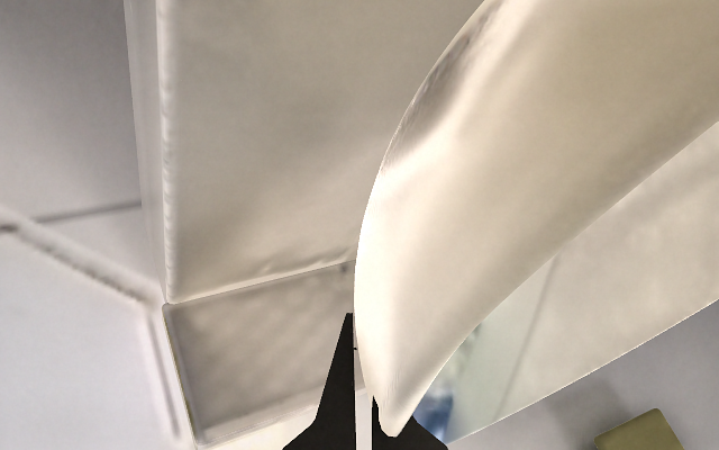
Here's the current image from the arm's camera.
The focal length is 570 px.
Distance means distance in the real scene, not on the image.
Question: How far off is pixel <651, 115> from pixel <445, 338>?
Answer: 3 cm

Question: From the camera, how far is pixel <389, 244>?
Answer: 9 cm

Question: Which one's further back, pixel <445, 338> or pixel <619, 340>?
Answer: pixel <619, 340>

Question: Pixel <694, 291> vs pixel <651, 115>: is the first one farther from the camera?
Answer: yes

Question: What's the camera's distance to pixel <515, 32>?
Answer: 7 cm

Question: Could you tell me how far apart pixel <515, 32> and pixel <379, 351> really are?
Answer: 5 cm

